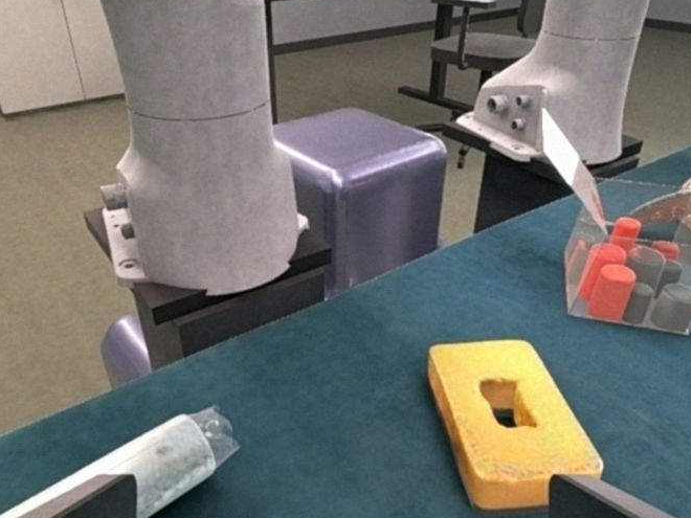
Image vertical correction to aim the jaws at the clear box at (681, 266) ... up
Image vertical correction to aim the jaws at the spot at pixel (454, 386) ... up
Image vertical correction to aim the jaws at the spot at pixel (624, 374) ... up
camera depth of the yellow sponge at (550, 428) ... 321 millimeters
